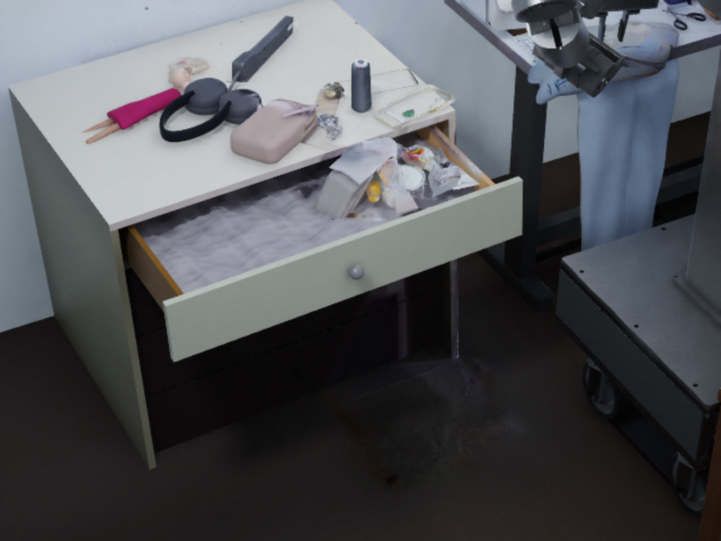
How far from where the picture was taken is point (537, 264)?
4315 millimetres

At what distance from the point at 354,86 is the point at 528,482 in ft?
3.06

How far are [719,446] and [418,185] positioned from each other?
0.79m

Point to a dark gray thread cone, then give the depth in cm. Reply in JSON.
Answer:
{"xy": [363, 102], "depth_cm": 360.3}

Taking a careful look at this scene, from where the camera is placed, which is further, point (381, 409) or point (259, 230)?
point (381, 409)

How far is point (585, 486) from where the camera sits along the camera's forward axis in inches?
145.81

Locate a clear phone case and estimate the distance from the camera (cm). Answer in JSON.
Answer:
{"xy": [425, 102], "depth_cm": 364.5}

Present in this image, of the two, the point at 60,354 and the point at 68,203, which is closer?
the point at 68,203

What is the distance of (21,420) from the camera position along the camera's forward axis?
12.693 ft

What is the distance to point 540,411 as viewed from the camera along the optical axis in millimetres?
3888

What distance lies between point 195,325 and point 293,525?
0.61 meters

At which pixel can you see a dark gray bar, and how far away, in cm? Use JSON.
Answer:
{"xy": [246, 59], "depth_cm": 372.8}

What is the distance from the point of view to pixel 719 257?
3444 mm

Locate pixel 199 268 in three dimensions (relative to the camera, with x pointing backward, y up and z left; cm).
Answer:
(-333.9, 0.3, 31.2)

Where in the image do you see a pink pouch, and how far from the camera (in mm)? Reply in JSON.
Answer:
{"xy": [273, 120], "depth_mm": 3538}

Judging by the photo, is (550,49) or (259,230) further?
(259,230)

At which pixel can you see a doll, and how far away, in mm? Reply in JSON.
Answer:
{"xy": [127, 114], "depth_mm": 3613}

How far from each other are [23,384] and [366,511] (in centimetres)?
88.7

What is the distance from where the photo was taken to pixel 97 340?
3.80 meters

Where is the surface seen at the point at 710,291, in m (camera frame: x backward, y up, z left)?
(-3.509, -0.043, -0.714)

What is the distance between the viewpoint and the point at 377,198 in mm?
3458

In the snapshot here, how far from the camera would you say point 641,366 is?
3478 millimetres

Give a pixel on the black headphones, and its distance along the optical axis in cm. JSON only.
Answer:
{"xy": [234, 112], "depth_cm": 358.5}
